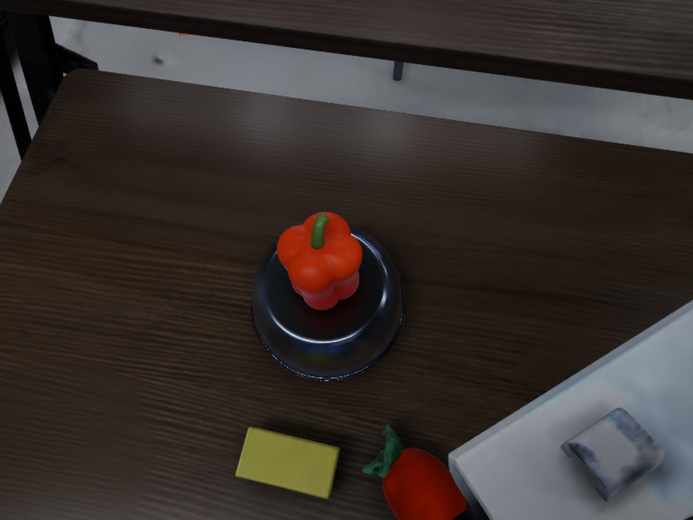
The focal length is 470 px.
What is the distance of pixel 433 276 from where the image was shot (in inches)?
14.52

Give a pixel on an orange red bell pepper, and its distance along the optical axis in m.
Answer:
(324,267), 0.260 m

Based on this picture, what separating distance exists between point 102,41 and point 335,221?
1.477 m

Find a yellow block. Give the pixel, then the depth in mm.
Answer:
[300, 464], 296 mm

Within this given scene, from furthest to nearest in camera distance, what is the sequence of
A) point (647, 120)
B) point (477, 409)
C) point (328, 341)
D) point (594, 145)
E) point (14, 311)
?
point (647, 120), point (594, 145), point (14, 311), point (477, 409), point (328, 341)

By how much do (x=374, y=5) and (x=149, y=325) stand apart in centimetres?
27.6

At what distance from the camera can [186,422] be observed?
1.100 feet

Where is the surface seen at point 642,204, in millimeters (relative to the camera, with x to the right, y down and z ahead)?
(241, -45, 386)

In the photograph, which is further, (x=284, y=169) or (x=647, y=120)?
(x=647, y=120)

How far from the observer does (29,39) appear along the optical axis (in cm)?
42.2

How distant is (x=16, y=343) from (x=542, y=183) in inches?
17.06

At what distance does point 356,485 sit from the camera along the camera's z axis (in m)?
0.318

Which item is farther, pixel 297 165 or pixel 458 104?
pixel 458 104

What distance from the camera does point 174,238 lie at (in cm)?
38.6

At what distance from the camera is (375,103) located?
1295 mm

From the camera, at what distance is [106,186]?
1.329 ft

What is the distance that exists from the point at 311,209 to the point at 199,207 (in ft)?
0.307

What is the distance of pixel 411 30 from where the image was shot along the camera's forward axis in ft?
0.949

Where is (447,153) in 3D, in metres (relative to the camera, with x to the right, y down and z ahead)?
(0.087, -0.092, 0.408)
